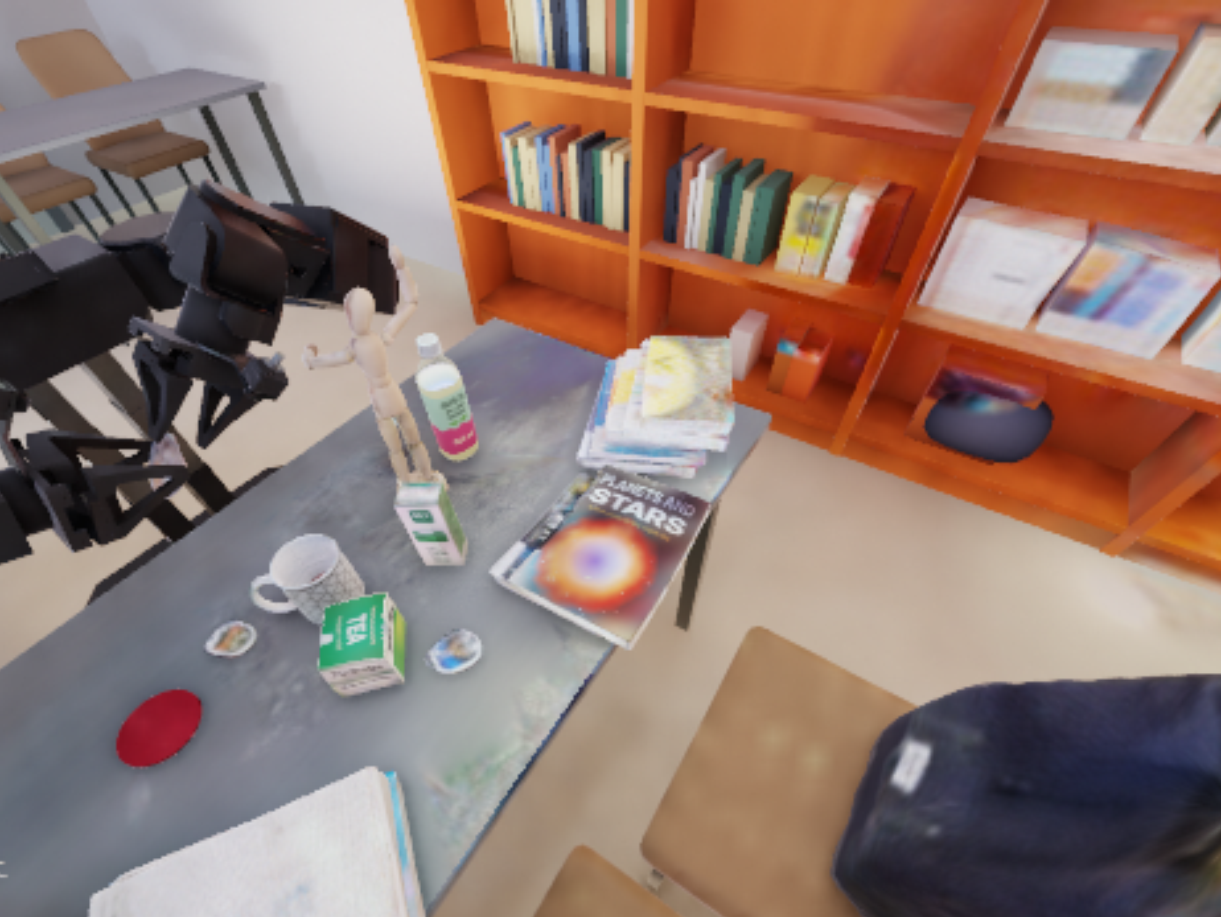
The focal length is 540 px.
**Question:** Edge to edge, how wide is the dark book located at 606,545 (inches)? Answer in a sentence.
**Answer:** For the dark book located at 606,545, the width is 6.7 in.

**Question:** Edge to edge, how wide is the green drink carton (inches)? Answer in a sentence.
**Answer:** Measured across, the green drink carton comes to 2.5 in.

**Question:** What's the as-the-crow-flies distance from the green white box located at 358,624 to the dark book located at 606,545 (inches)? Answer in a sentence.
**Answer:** As the crow flies, the green white box located at 358,624 to the dark book located at 606,545 is 12.0 in.

